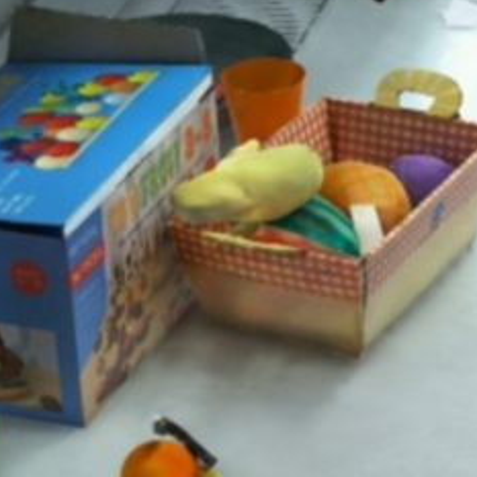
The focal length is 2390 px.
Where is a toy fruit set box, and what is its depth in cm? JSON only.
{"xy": [39, 218], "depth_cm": 176.8}
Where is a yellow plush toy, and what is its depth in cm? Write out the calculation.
Pixel: (258, 193)
Opposite edges: (195, 223), (313, 148)
Span in the image = sqrt((313 - 195)**2 + (223 - 148)**2) = 140 px
Physical span ~ 11.4 cm
Depth = focal length * physical span / span in the image = 2390 * 11.4 / 140 = 194.6 cm
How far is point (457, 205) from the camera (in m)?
1.978
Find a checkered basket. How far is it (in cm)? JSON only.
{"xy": [228, 285], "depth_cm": 191.6}
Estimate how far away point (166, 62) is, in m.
2.011
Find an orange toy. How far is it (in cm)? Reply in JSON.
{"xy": [185, 459], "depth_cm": 170.0}
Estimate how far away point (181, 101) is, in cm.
193.4
